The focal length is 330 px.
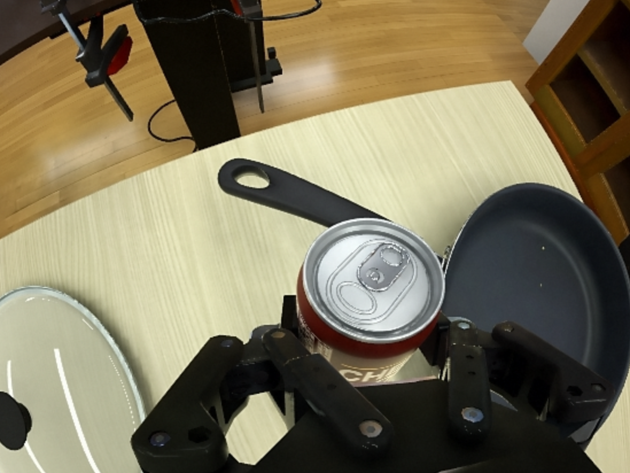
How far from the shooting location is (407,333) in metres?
0.104

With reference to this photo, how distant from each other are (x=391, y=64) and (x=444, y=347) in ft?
4.799

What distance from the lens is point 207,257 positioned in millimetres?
305

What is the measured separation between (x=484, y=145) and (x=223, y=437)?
16.26 inches

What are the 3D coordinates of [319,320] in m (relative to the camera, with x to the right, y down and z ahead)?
(0.002, 0.029, 0.112)

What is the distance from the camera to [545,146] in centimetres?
38.1

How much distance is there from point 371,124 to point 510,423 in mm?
342

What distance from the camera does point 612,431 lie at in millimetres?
270

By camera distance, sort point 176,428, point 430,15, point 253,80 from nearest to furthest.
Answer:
point 176,428 → point 253,80 → point 430,15

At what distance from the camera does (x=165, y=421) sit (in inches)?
2.67

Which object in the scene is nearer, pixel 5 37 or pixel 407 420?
pixel 407 420

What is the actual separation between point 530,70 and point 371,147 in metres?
1.750

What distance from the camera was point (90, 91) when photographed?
120.5cm

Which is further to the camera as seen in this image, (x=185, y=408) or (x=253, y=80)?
(x=253, y=80)

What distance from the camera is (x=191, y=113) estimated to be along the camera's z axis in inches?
22.30

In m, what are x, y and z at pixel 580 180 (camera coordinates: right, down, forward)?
(1.137, -0.241, 1.109)

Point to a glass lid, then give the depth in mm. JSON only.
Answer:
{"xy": [49, 346], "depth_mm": 236}

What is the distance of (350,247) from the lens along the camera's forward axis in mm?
131
